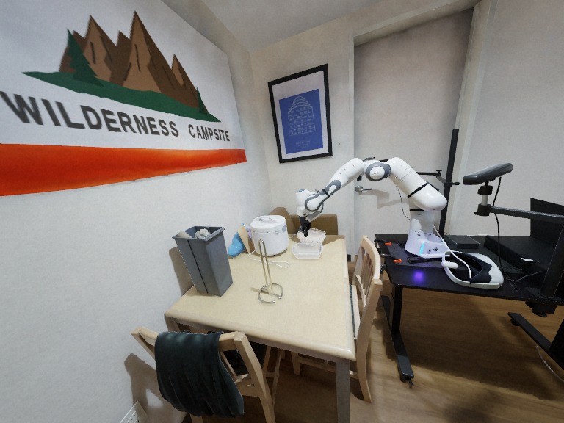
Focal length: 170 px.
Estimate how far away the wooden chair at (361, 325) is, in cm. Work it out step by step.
Actual span ≈ 78.5 cm
Edge pixels: (357, 378), (369, 240)
Apparent span = √((369 - 357)² + (378 - 240)²) = 139 px
Depth = focal length × actual span / apparent span = 170 × 78.5 / 139 = 96.0 cm
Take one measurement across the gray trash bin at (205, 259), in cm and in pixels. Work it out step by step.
Actual span ≈ 41.0 cm
Edge pixels: (194, 226), (225, 291)
Apparent span = √((225 - 194)² + (291 - 226)²) = 72 px
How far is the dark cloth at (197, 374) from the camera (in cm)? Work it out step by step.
Actual span ≈ 26.6 cm
Edge pixels: (157, 377), (228, 372)
Apparent span = √((228 - 157)² + (377 - 372)²) = 71 px
Depth = focal length × actual span / apparent span = 170 × 26.6 / 71 = 63.7 cm
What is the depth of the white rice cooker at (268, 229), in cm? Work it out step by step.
Actual span ≈ 28.3 cm
Edge pixels: (267, 215), (272, 255)
Apparent span = √((272 - 267)² + (255 - 215)²) = 40 px
Depth = focal length × actual span / apparent span = 170 × 28.3 / 40 = 120.3 cm
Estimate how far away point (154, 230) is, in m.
0.838
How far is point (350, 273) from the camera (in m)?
2.046
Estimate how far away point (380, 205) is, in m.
2.059
